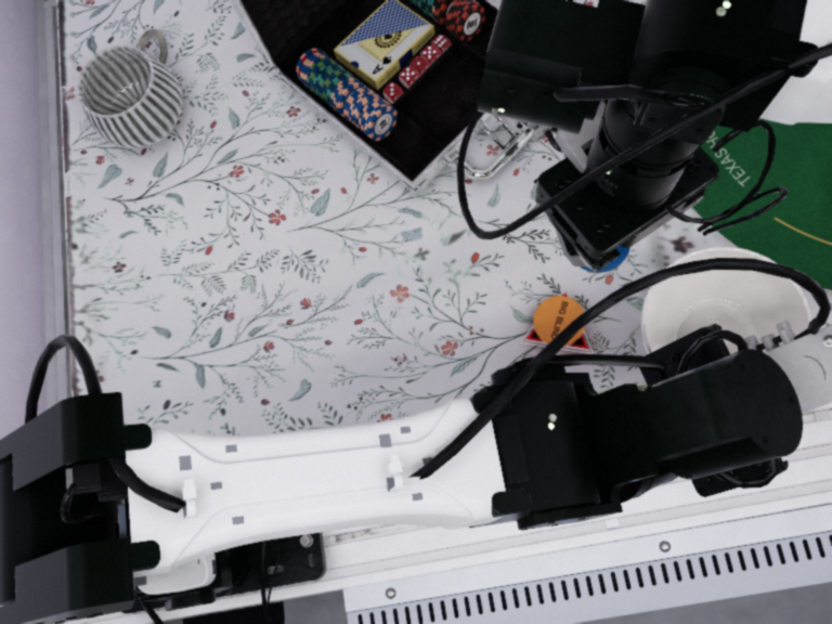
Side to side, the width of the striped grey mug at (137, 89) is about ten centimetres.
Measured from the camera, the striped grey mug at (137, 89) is ninety-seven centimetres away.
